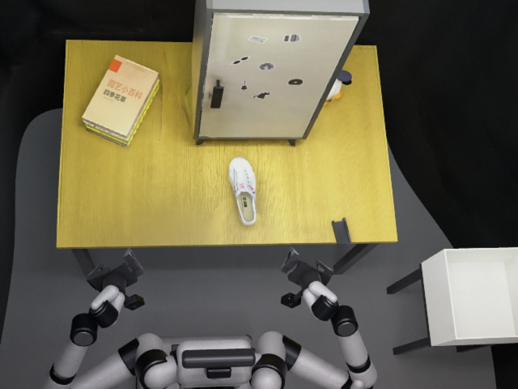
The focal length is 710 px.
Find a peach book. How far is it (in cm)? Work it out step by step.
Position in the image: (135, 88)
Edges: (103, 130), (136, 64)
Size in the image = √((136 - 103)² + (130 - 64)²) = 74 px
Physical size ≈ 26.9 cm
Depth = focal length · physical size / size in the image = 710 · 26.9 / 74 = 258.1 cm
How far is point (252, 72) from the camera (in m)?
2.001
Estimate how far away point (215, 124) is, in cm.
233.6
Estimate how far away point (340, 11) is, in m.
1.724
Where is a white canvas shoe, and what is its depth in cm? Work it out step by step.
Position in the image: (247, 197)
Edges: (233, 193), (255, 188)
Size in the image = √((255 - 233)² + (193 - 188)²) = 23 px
Physical size ≈ 8.3 cm
Depth = focal length · physical size / size in the image = 710 · 8.3 / 23 = 256.2 cm
